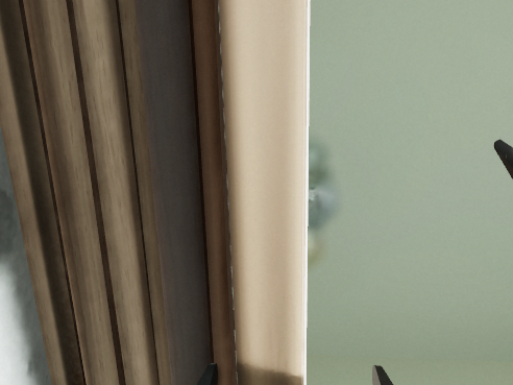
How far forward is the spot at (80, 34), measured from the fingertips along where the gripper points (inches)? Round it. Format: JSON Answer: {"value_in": 2}
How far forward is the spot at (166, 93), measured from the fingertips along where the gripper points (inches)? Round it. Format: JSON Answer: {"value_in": 1}
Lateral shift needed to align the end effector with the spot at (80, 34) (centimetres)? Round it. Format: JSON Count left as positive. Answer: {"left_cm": 7}
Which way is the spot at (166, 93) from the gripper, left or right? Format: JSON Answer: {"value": "left"}
